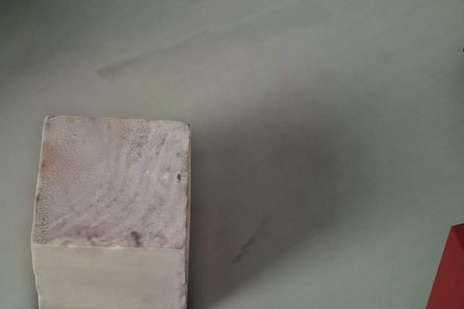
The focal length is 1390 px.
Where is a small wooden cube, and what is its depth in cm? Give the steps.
Location: (102, 178)
Edges: (34, 211), (190, 215)
Size in pixels = sqrt((190 - 34)**2 + (215 - 211)**2) = 156 px
Physical size ~ 3.9 cm
Distance from the camera = focal length * physical size / size in pixels = 1390 * 3.9 / 156 = 34.8 cm
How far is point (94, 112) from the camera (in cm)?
41.6
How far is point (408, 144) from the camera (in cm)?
40.9
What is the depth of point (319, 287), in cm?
38.2
